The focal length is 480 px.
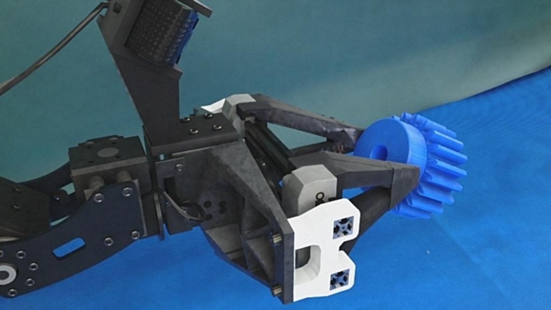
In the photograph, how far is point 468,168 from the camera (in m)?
0.56

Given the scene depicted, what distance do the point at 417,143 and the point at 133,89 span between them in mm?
171

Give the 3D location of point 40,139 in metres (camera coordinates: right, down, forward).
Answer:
(-0.286, -0.019, 0.587)

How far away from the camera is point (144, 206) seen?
237 mm

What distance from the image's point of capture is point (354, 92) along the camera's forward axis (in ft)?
2.21

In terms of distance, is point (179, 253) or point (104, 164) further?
point (179, 253)

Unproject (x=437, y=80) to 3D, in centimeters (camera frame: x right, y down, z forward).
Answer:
(23.3, -10.6, 69.4)

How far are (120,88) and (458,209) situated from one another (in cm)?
41.3

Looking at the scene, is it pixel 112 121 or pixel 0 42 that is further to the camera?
pixel 112 121

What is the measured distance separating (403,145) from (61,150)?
0.46 meters

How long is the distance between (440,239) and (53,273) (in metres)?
0.37

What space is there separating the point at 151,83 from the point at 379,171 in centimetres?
12.2

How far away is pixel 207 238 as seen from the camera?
258 mm

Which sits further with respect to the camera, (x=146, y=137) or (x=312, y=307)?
(x=312, y=307)

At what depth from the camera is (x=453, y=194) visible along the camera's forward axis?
20.86 inches

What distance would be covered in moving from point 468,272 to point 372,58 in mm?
332

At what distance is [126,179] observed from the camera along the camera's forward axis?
21.8 cm

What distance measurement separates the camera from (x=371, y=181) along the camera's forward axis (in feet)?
0.81

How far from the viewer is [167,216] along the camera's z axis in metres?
0.24

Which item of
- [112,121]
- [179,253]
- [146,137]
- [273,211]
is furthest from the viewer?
[112,121]

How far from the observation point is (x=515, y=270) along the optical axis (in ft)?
1.41

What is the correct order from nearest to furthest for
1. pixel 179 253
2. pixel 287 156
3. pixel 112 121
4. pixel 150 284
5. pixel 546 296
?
1. pixel 287 156
2. pixel 546 296
3. pixel 150 284
4. pixel 179 253
5. pixel 112 121

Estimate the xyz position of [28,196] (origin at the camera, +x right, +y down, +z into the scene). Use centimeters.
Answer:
(-12.3, 2.1, 24.0)
